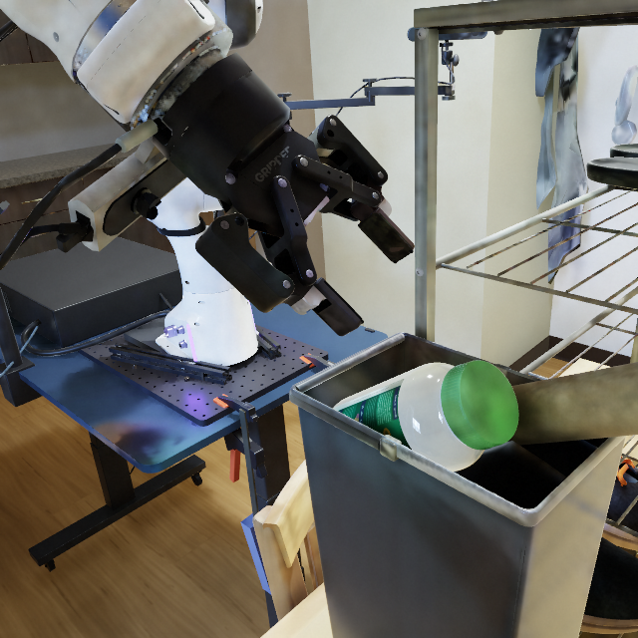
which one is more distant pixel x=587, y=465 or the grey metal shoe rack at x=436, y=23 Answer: grey metal shoe rack at x=436, y=23
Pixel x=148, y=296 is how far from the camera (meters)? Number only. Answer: 1.44
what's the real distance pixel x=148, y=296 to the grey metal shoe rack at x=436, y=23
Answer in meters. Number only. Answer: 1.11
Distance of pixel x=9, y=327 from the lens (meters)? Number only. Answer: 1.21
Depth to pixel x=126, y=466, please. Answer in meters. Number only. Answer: 1.92
